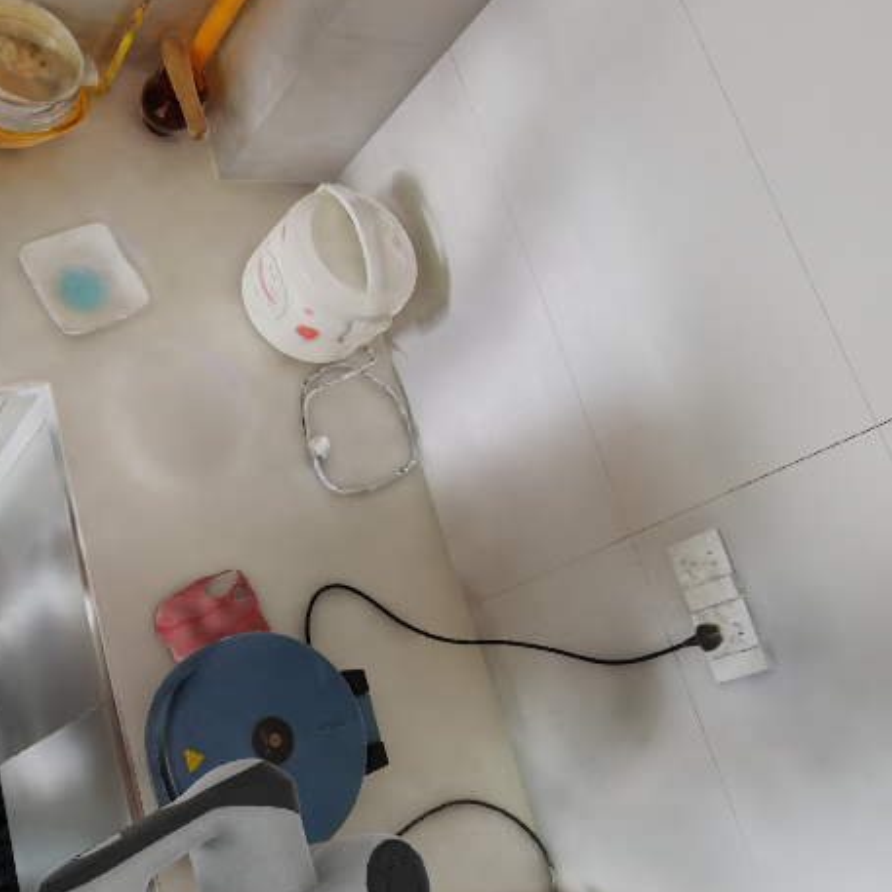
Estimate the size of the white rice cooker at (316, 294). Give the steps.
Physical size ≈ 27.9 cm
Opposite edges: (274, 345), (386, 211)
Size in the image = √((386 − 274)² + (345 − 211)²) = 175 px
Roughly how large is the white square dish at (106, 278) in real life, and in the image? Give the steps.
Physical size ≈ 16.3 cm
Opposite edges: (62, 232), (108, 323)
Size in the image = √((108 − 62)² + (323 − 232)²) = 102 px
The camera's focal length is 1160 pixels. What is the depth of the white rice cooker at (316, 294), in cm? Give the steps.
Distance from the camera = focal length × physical size / size in the image = 1160 × 27.9 / 175 = 184.9 cm
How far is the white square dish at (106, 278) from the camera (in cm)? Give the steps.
Distance from the camera = focal length × physical size / size in the image = 1160 × 16.3 / 102 = 185.4 cm
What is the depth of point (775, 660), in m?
1.369
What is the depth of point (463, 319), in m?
1.825
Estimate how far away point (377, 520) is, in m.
1.856
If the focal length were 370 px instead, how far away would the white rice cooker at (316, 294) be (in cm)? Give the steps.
Distance from the camera = focal length × physical size / size in the image = 370 × 27.9 / 175 = 59.0 cm
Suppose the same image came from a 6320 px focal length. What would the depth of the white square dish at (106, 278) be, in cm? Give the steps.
Distance from the camera = focal length × physical size / size in the image = 6320 × 16.3 / 102 = 1010.0 cm
